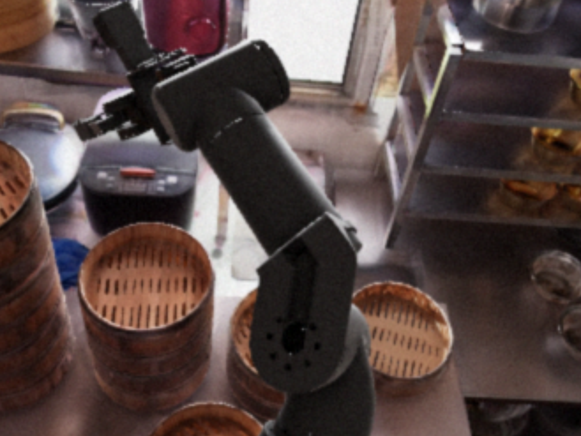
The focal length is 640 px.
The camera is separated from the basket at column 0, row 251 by 32 in.
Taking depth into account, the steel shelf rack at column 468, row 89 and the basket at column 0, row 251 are 41 in apart.
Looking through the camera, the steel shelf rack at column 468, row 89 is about 56 in away.
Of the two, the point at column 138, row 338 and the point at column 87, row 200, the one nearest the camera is the point at column 138, row 338.
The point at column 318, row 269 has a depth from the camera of 20 in.
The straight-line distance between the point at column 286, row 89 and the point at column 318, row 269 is 8 in.
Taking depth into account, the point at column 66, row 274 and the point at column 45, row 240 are 21 in apart.
